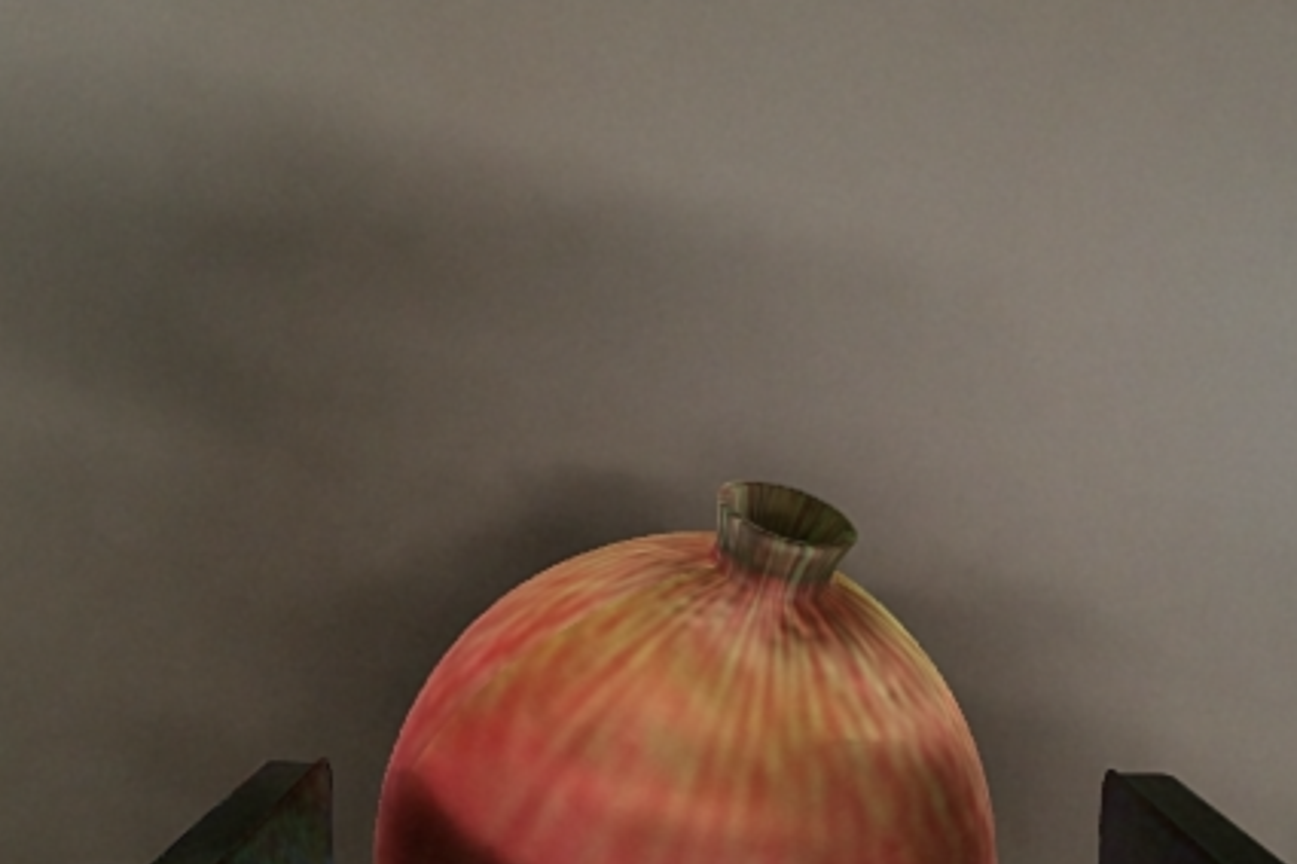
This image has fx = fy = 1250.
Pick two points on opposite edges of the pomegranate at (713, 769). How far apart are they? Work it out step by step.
Real size ≈ 6.9 cm
Edge pixels: (381, 786), (979, 756)
Size in the image = √((979 − 381)² + (786 − 756)²) = 599 px
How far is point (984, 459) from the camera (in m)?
0.190
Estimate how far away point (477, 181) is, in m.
0.185
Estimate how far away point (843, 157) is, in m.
0.184
